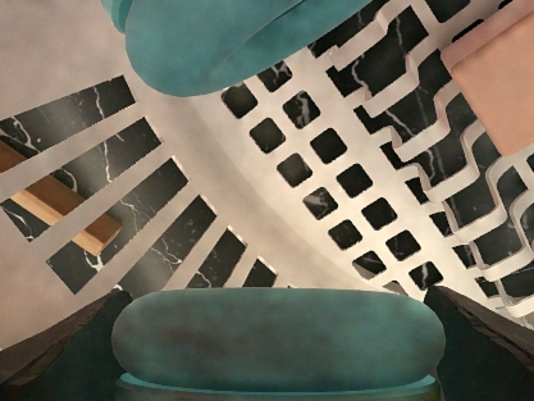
fingertip plane to the white plastic basket at pixel [4, 83]	7 centimetres
the white plastic basket at pixel [4, 83] lateral displacement from the jaws	9 centimetres to the left
